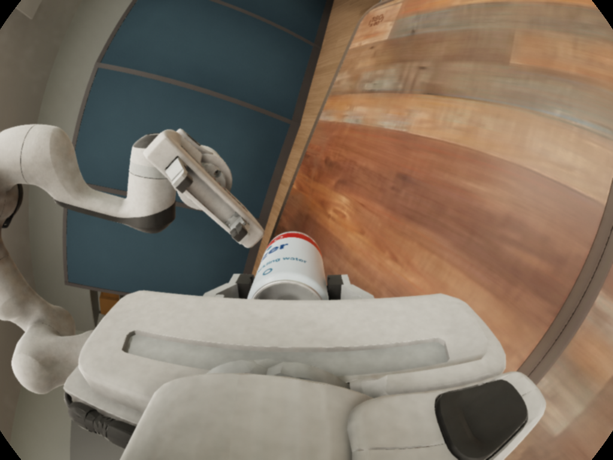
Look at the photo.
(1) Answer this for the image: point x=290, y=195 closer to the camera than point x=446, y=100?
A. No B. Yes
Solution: A
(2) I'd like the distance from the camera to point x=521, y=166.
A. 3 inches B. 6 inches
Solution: B
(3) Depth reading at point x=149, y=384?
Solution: 3 inches.
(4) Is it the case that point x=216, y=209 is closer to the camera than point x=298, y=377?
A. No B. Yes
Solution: A
